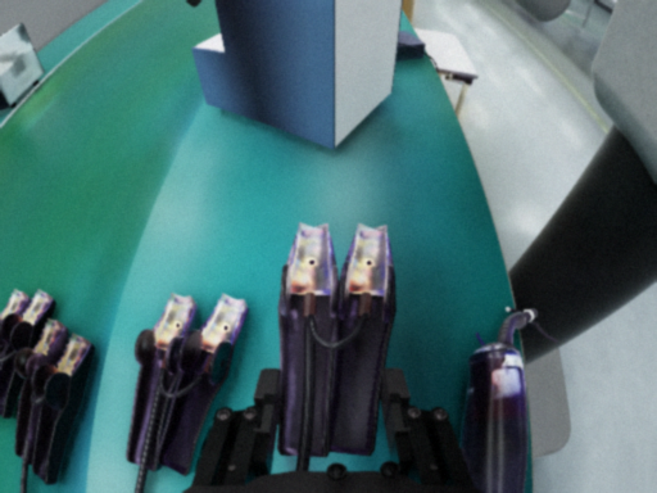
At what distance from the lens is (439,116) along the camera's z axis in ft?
1.122

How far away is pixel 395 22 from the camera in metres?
0.266

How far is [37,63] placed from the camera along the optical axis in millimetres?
473

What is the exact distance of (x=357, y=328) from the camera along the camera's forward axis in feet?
0.494

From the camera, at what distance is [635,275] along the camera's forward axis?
194 millimetres

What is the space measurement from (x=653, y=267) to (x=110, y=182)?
1.687 ft

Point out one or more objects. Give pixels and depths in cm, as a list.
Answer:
- dark purple clamp (324, 385): 14.8 cm
- dark electric screwdriver (499, 402): 14.8 cm

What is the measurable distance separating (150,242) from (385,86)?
273 mm

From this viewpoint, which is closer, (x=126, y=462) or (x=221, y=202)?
(x=126, y=462)

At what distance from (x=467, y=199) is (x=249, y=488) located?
26.7cm

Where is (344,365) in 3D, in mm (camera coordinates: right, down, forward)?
(8, 57, 154)

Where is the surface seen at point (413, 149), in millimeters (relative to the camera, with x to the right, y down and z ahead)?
(83, -94, 308)

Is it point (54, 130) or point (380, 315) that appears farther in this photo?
point (54, 130)

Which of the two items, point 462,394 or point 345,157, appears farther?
point 345,157

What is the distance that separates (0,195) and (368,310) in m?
0.510

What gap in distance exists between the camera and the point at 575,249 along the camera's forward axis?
9.53 inches

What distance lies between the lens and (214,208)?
270mm

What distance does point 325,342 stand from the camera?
0.145 metres
